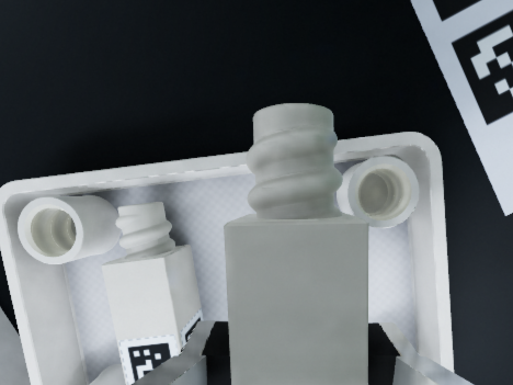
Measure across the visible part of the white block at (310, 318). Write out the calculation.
True span ≈ 2.9 cm
Edge pixels: (228, 318), (368, 318)
Apparent span = 368 - 228 = 140 px
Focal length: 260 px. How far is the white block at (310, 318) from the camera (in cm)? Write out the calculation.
Depth = focal length * true span / apparent span = 260 * 2.9 / 140 = 5.4 cm
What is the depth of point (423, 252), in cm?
12.9
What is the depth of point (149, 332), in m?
0.121
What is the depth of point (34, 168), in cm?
15.2
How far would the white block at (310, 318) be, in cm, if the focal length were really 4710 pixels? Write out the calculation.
Depth = focal length * true span / apparent span = 4710 * 2.9 / 140 = 97.6 cm
